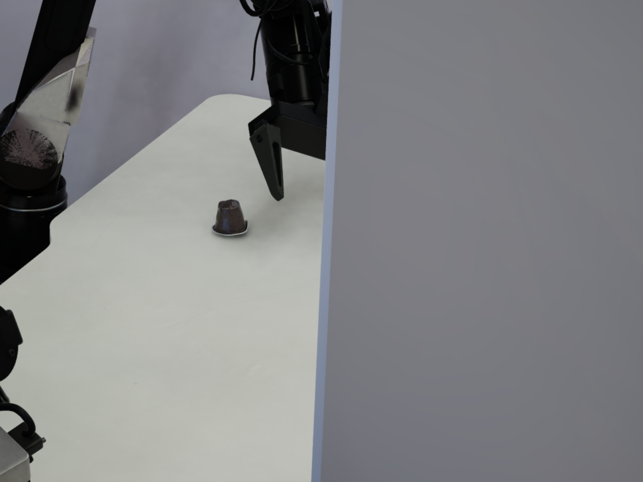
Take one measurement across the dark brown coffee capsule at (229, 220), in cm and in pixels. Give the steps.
Real size ≈ 3.5 cm
Edge pixels: (229, 199), (229, 235)
Size in the image = 235 - 199 = 36 px
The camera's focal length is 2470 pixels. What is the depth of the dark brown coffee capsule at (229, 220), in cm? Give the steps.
Depth = focal length × real size / size in the image = 2470 × 3.5 / 36 = 240.1 cm
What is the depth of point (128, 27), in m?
2.765
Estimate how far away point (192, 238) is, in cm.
238.5
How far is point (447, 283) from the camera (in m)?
1.270
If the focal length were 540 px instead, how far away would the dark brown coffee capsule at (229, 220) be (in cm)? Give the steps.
Depth = focal length × real size / size in the image = 540 × 3.5 / 36 = 52.5 cm
